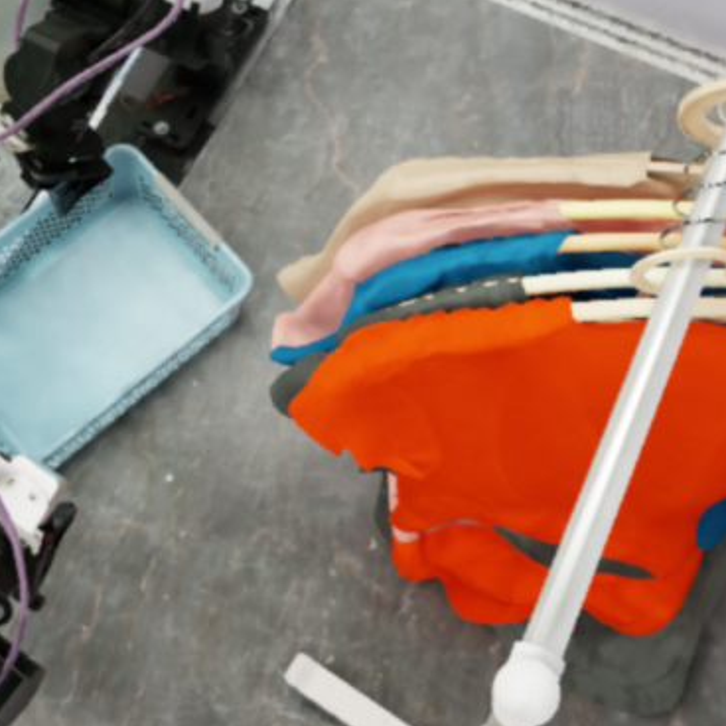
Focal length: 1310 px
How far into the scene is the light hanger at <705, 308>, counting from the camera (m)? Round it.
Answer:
0.8
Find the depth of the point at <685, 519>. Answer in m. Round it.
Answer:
1.2
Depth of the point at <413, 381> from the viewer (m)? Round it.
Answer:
0.9
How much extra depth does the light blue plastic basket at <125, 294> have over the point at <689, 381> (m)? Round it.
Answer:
0.4
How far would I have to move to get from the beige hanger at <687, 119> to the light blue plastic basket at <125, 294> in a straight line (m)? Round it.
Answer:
0.7
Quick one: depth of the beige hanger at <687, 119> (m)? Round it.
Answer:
0.8
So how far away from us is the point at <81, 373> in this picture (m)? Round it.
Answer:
1.3
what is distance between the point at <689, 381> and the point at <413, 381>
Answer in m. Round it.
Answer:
0.2
